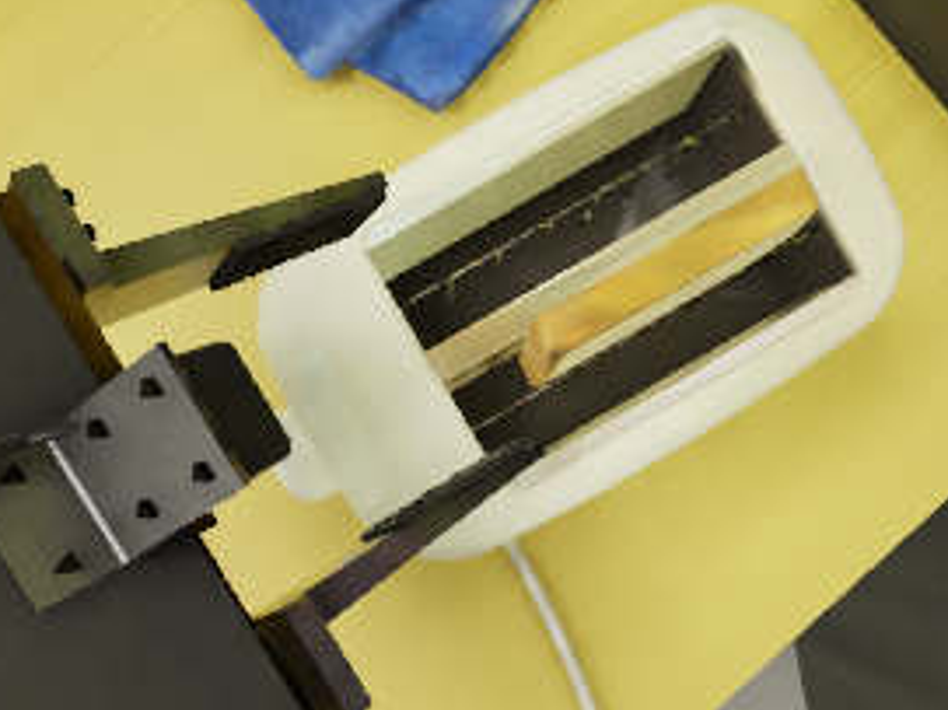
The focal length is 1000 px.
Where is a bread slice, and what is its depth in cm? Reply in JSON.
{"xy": [732, 232], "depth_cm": 32.2}
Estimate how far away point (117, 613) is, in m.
0.18
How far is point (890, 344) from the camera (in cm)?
52.7
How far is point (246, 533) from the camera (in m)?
0.51
